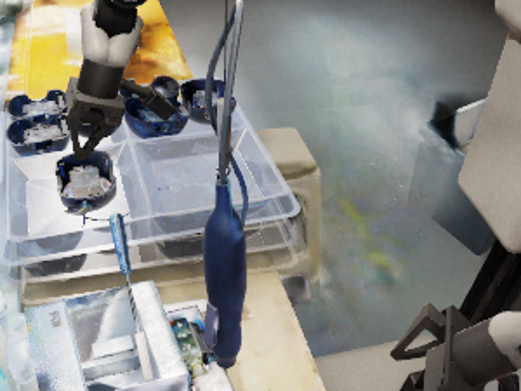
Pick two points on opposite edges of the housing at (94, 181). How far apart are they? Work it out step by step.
True size ≈ 8.1 cm
Endpoints: (57, 187), (116, 178)
Size in the image = √((116 − 57)² + (187 − 178)²) = 60 px
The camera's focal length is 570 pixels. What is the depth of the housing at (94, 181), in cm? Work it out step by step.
Depth = focal length × true size / size in the image = 570 × 8.1 / 60 = 77.0 cm
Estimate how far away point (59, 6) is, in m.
1.521
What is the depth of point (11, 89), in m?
1.139
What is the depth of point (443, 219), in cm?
198.2
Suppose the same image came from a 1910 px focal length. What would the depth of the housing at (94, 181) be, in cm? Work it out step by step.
Depth = focal length × true size / size in the image = 1910 × 8.1 / 60 = 257.9 cm
